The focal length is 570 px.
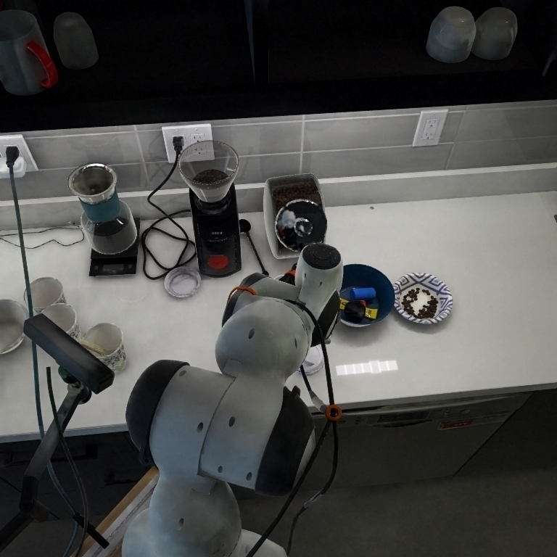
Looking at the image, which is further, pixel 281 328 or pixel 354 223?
pixel 354 223

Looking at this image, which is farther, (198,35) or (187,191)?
(187,191)

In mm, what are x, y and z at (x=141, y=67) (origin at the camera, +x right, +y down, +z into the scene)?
(-224, -343, 933)

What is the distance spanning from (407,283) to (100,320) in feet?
2.559

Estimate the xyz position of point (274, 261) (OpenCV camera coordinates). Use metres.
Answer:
(-0.011, -0.045, 1.528)

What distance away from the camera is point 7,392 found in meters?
1.312

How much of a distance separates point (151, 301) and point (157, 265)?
0.110 metres

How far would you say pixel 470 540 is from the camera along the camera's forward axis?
77.42 inches

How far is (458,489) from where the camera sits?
2.062 metres

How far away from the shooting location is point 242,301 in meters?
0.828

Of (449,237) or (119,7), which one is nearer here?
(119,7)

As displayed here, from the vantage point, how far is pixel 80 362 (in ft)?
2.953

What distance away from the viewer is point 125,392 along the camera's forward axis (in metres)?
1.316

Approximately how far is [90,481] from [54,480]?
47.5cm

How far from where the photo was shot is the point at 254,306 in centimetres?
71.9

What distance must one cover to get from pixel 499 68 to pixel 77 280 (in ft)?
3.596

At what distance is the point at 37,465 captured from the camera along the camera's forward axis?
90.7 cm
